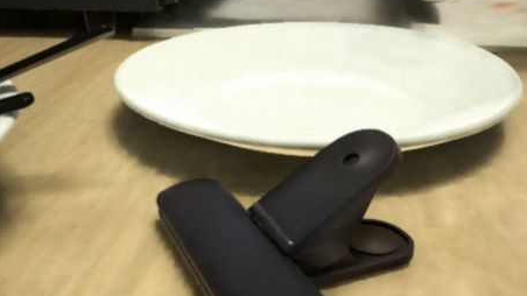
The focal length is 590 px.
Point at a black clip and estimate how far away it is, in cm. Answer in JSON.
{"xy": [262, 287], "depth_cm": 13.7}
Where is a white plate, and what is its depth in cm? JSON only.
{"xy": [210, 84], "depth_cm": 29.2}
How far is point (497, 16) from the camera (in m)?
0.42
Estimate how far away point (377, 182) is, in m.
0.15
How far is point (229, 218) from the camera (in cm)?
16.4
